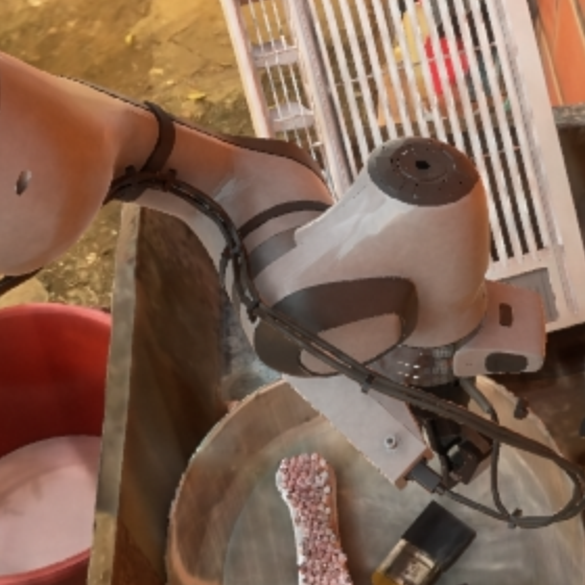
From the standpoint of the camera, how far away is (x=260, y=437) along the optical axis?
101.6 cm

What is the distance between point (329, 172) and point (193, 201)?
1.287ft

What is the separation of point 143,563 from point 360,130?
1.559ft

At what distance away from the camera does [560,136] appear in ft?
3.533

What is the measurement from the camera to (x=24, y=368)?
72.21 inches

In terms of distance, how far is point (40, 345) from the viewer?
5.933 ft

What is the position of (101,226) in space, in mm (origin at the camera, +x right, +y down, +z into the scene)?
(-501, -167, 2723)

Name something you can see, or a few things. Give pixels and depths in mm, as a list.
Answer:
- pink scrub brush (316, 510): 959 mm
- yellow paintbrush (427, 554): 935 mm

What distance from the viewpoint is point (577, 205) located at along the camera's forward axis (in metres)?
1.121

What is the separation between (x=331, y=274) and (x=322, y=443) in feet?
1.405

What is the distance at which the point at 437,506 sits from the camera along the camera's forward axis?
37.98 inches

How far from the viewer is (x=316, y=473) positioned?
0.980 metres

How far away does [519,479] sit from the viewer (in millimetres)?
961

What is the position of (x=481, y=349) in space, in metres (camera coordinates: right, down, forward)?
(0.135, 0.041, 0.724)
